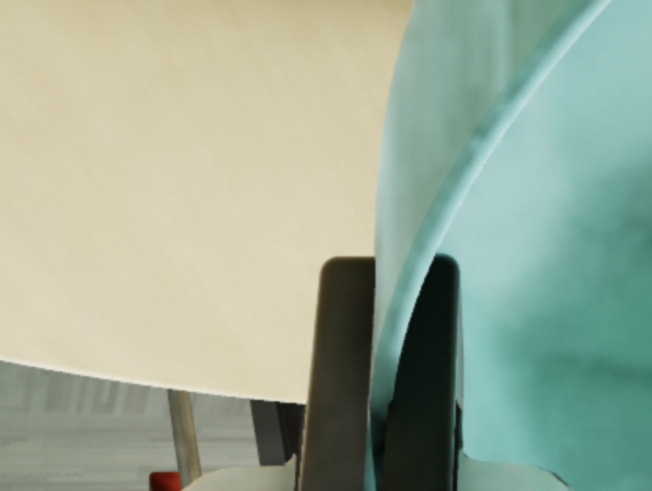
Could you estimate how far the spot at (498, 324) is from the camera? Approx. 19.4 cm
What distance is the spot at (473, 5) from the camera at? Approx. 11.5 cm
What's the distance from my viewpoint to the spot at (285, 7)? Approx. 21.8 cm
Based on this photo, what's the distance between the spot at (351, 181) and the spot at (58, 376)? Approx. 115.6 cm
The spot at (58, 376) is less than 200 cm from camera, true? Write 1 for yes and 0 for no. 1
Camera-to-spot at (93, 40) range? Approx. 21.7 cm
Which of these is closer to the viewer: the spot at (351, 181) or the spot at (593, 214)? The spot at (593, 214)
